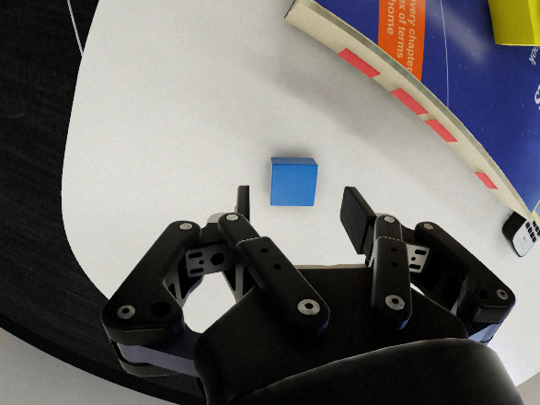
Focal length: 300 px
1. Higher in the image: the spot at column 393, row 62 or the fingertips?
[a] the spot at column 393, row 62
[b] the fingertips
[a] the spot at column 393, row 62
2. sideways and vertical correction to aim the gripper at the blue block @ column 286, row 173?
left by 0.4 centimetres; up by 0.8 centimetres
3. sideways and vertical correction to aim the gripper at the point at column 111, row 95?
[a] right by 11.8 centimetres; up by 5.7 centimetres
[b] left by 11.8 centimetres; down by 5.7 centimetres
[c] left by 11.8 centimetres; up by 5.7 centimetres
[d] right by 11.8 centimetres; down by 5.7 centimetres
[c] left by 11.8 centimetres; up by 5.7 centimetres
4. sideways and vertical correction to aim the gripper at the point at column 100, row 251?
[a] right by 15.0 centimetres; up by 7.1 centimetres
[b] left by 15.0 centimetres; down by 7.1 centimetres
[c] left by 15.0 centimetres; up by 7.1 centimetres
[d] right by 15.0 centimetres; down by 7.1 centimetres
[b] left by 15.0 centimetres; down by 7.1 centimetres
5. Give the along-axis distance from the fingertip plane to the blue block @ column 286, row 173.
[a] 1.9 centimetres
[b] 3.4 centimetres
[a] 1.9 centimetres
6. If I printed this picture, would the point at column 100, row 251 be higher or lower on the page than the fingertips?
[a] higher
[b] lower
[b] lower
